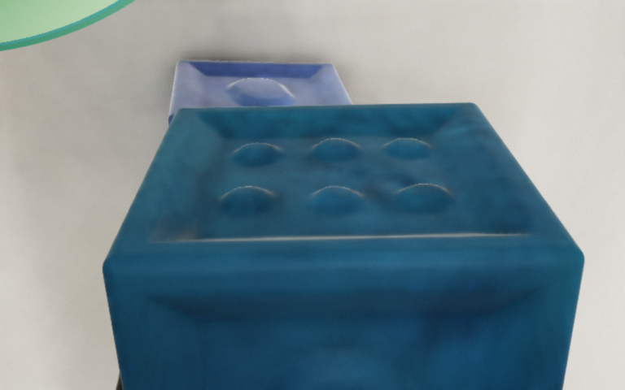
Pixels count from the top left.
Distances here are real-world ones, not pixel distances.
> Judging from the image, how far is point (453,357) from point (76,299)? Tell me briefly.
Around 22.6 centimeters, point to point.
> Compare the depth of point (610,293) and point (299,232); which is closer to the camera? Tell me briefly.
Going with point (299,232).
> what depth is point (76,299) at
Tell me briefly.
It's roughly 28.2 centimeters from the lens.
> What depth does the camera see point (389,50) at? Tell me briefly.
24.8 centimeters or so.
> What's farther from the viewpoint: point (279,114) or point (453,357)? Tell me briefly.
Probably point (279,114).
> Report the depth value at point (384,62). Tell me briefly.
Depth: 25.0 centimeters.
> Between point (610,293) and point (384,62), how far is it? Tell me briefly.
They're about 15.2 centimeters apart.
